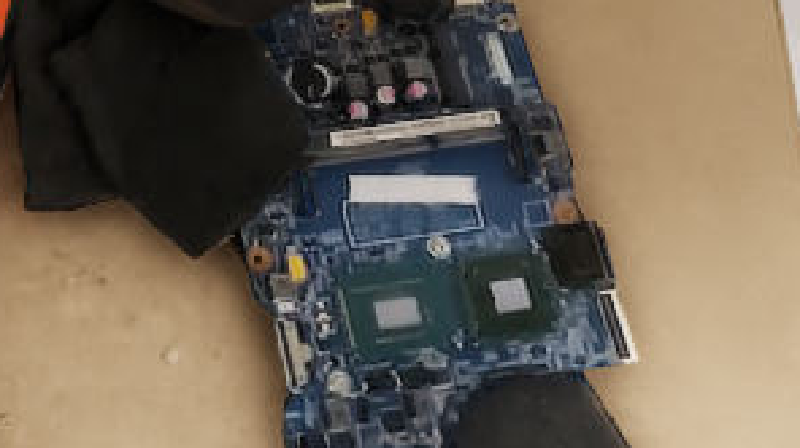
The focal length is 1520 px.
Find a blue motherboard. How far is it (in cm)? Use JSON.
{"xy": [433, 282], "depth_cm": 43.5}
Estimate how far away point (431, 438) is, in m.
0.414
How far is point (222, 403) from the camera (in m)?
0.427
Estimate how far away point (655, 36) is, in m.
0.497
